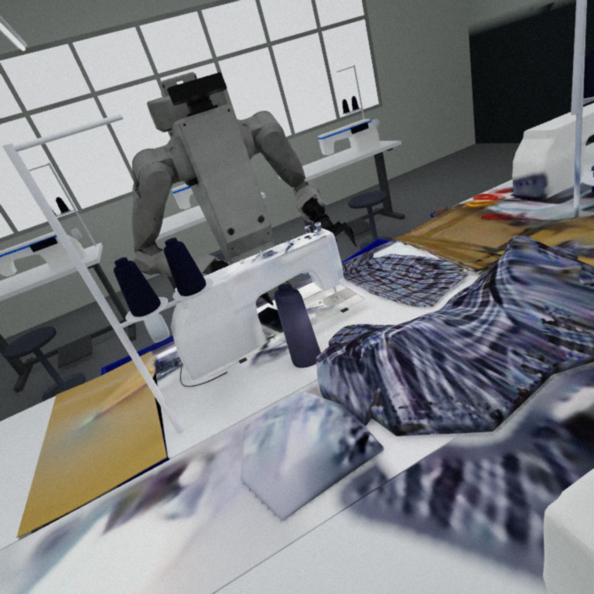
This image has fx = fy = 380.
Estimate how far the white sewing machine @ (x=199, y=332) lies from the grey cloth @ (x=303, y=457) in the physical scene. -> About 49.4 centimetres.
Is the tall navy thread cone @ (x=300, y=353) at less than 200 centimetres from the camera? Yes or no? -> Yes.
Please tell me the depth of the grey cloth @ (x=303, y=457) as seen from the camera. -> About 75.6 centimetres.
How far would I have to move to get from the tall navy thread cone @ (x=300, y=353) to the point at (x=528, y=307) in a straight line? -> About 55.5 centimetres.
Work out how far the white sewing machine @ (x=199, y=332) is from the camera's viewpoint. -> About 109.2 centimetres.
